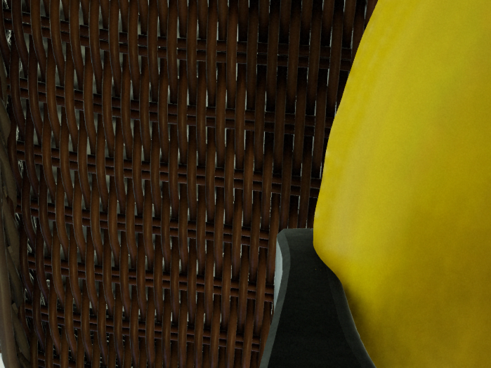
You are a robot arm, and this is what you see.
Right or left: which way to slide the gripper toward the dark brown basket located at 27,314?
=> Looks like left.
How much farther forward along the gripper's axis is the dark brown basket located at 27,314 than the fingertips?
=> About 99 mm.
